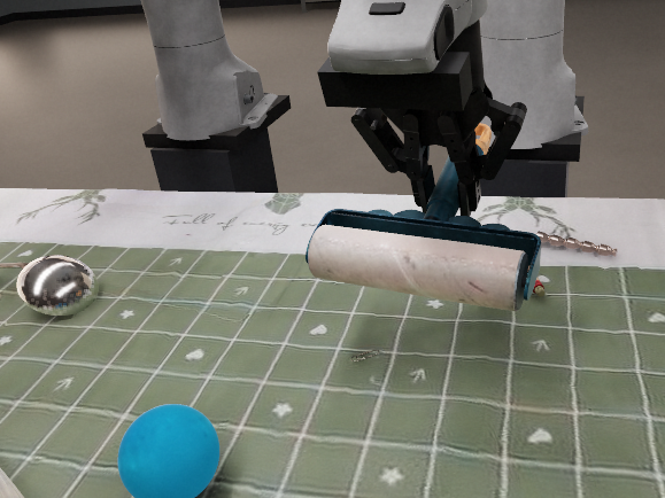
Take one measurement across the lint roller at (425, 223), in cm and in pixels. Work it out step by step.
Real size ≈ 16.4 cm
Edges: (337, 208), (540, 244)
Size in pixels = √((540 - 337)² + (244 - 208)²) = 206 px
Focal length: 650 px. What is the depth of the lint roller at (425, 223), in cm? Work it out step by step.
Distance from the camera = focal length × real size / size in pixels = 650 × 16.4 / 206 = 51.7 cm
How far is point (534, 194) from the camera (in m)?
0.88
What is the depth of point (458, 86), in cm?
37.6
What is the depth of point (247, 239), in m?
0.74
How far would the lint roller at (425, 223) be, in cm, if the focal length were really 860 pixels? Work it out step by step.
Distance from the camera = focal length × real size / size in pixels = 860 × 16.4 / 206 = 68.5 cm
